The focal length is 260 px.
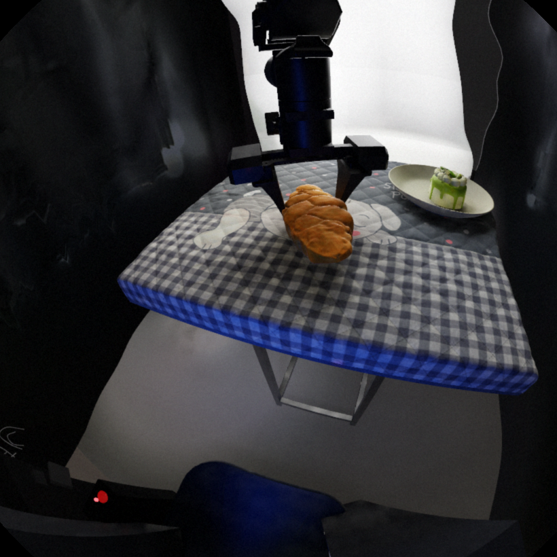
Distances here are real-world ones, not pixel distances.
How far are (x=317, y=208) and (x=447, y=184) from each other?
228 millimetres

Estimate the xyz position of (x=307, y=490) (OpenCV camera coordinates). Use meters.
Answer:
(0.070, 0.530, 0.481)

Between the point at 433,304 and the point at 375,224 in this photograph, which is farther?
the point at 375,224

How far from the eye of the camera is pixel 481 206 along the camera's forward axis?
0.327 meters

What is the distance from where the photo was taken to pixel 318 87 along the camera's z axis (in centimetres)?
19.6

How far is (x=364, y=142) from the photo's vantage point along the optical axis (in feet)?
0.855

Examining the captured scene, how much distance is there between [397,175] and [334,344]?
14.05 inches

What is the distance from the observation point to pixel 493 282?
8.95 inches

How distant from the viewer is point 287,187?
43.8cm

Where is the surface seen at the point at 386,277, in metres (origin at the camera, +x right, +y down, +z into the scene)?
(0.115, -0.001, 0.256)

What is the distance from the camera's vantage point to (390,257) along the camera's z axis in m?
0.278

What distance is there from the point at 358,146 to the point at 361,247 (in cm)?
12.0

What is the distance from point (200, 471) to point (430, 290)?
2.262 ft

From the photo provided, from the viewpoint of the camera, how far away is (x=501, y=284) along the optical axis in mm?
222

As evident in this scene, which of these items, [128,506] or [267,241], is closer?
[267,241]

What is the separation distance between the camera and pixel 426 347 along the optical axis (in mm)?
189

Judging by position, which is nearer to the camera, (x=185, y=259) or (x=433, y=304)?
(x=433, y=304)
